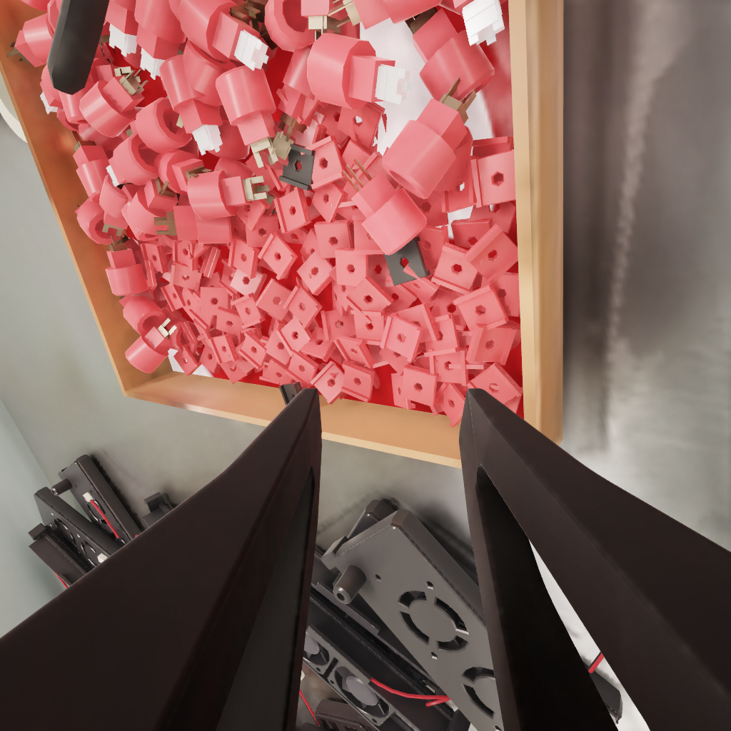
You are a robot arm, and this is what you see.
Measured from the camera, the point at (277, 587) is 7.0 centimetres away.
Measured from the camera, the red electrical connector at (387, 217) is 13.8 centimetres away.
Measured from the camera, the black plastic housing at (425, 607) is 20.0 centimetres away.
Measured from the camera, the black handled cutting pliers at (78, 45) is 13.6 centimetres away.
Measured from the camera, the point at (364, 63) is 12.2 centimetres away.
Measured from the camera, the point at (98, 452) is 40.1 centimetres away.
